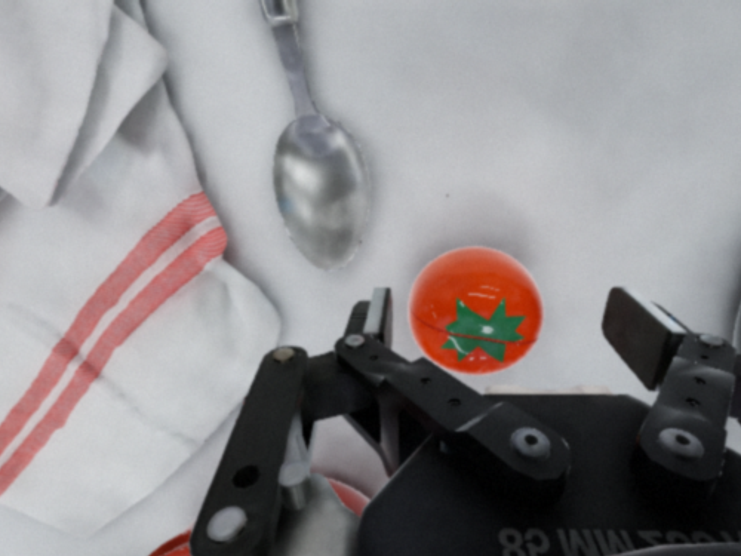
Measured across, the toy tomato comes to 57 millimeters.
